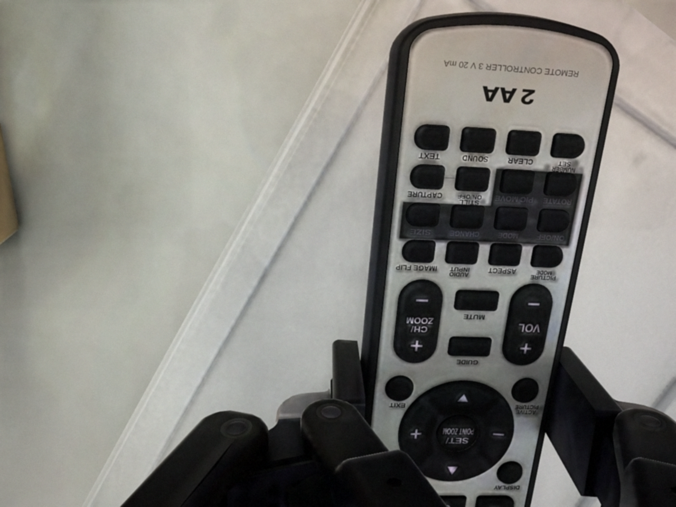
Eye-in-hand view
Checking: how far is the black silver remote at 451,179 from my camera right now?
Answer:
Around 5.3 inches.
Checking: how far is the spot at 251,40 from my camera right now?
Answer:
Around 11.3 inches.
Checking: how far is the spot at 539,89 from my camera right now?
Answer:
Around 5.1 inches.
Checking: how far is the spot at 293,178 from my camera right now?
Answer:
Around 7.4 inches.
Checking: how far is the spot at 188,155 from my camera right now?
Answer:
Around 11.8 inches.
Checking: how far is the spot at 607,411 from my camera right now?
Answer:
Around 5.1 inches.
